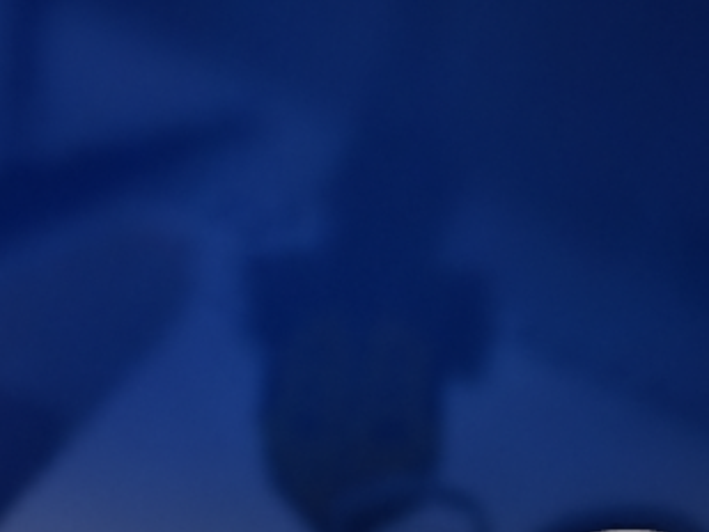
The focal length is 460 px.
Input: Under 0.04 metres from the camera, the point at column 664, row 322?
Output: no
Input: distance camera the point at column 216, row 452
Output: It's roughly 0.09 metres from the lens.
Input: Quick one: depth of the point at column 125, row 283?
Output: Estimated at 0.08 metres.
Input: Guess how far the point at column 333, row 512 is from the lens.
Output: 0.10 metres, roughly.
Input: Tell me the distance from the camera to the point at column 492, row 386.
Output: Maybe 0.08 metres.
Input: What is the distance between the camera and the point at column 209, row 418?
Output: The point at column 209, row 418 sits about 0.09 metres away.
